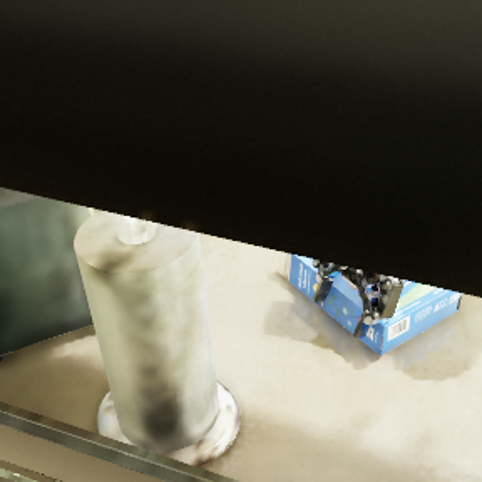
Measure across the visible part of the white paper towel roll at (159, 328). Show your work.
Real size: about 12.4 cm
Edge pixels: (97, 336), (209, 322)
Size in pixels = sqrt((209 - 97)^2 + (336 - 322)^2) = 113 px
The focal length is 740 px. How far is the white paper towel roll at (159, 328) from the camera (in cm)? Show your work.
Distance = focal length * real size / size in pixels = 740 * 12.4 / 113 = 81.2 cm
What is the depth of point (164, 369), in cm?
82.4
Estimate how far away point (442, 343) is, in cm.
108.6
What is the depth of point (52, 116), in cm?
55.5
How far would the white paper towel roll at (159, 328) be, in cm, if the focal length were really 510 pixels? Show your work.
Distance = focal length * real size / size in pixels = 510 * 12.4 / 113 = 56.0 cm
